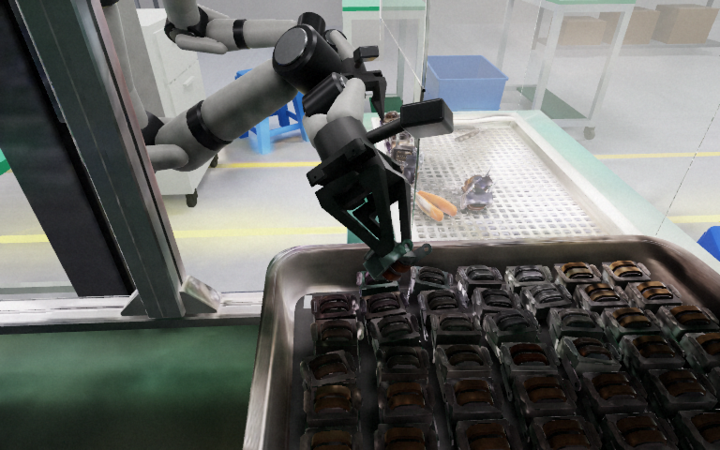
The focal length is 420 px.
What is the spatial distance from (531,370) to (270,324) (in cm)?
25.2

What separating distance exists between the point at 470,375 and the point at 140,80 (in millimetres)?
665

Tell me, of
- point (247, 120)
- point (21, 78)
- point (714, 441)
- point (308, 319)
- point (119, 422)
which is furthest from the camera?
point (21, 78)

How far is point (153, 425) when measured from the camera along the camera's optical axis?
39.9 cm

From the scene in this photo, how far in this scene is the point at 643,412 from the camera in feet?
1.229

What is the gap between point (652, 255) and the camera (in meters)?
0.517

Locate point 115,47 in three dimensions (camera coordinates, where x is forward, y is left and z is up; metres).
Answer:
(0.480, 0.281, 0.204)

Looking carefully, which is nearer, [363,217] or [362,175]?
[362,175]

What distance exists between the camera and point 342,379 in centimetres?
38.8

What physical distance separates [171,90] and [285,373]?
5.763 ft

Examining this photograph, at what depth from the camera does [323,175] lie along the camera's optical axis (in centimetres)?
38.6

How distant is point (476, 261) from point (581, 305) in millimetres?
125

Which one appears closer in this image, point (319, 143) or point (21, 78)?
point (319, 143)

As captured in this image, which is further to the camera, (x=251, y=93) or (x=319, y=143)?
(x=251, y=93)

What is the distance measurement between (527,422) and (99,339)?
46.9 cm

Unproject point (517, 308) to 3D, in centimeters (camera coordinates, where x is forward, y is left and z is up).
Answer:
(46.2, -17.5, -9.3)

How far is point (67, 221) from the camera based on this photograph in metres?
0.759

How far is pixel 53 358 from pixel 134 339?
82 mm

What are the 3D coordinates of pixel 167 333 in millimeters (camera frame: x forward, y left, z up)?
(492, 227, -128)

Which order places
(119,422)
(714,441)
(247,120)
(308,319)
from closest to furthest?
(714,441), (119,422), (308,319), (247,120)

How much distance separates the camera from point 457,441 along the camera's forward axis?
0.356 m

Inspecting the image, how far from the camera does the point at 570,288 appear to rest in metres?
0.500

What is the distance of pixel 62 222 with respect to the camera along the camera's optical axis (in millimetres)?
760
